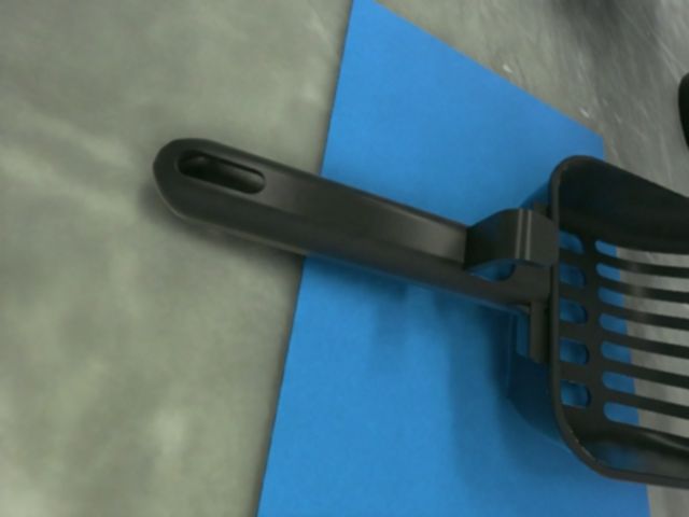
camera depth of the black slotted litter scoop at pixel (296, 199) = 7.0 cm
depth at the surface at (85, 79) = 7.4 cm
closest to lens, the surface at (647, 236) or the surface at (482, 474) = the surface at (482, 474)
the surface at (382, 325) distance from lens = 8.6 cm
less depth (the surface at (651, 52) vs the surface at (385, 89)) = the surface at (385, 89)
